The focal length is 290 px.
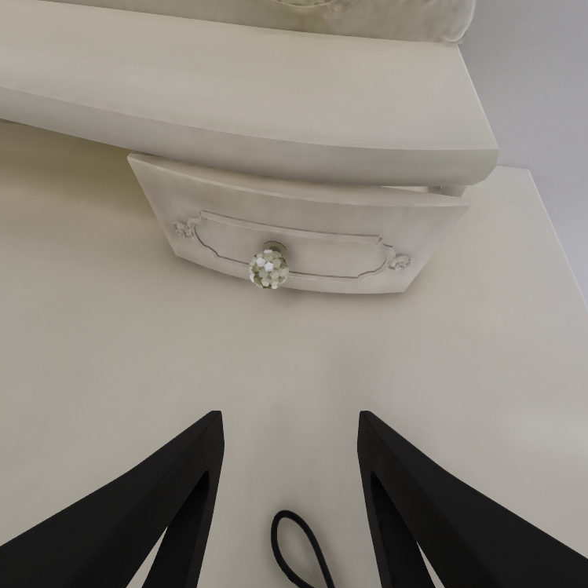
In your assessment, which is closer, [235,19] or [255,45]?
[255,45]

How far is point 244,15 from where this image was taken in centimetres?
20.2

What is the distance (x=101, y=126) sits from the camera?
137 mm

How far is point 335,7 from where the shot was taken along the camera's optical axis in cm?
18.6

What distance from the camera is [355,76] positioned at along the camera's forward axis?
15.9 cm

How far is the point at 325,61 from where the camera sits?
17.2 cm

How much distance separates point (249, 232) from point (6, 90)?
0.130 meters

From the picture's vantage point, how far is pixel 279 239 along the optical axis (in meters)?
0.158

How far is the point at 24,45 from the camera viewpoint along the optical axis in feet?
0.543

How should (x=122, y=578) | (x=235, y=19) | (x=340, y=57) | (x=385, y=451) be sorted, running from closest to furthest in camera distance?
(x=122, y=578), (x=385, y=451), (x=340, y=57), (x=235, y=19)

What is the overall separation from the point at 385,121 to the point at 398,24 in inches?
4.76

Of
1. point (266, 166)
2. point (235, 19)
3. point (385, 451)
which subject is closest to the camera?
point (385, 451)

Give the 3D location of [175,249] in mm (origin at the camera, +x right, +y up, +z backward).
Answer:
(-85, 32, -209)

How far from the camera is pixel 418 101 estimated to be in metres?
0.142

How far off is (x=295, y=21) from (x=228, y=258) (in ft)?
0.551

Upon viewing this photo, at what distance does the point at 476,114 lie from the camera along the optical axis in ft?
0.444

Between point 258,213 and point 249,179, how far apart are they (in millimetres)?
16

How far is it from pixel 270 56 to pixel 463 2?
4.62 inches

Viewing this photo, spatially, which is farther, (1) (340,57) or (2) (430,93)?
(1) (340,57)

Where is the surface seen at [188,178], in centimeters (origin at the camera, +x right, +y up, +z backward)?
(-5.0, 5.5, -13.9)

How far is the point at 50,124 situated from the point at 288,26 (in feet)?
0.536

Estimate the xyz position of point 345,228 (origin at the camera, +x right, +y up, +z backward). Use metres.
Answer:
(0.025, 0.032, -0.143)

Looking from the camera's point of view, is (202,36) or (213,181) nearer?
(213,181)
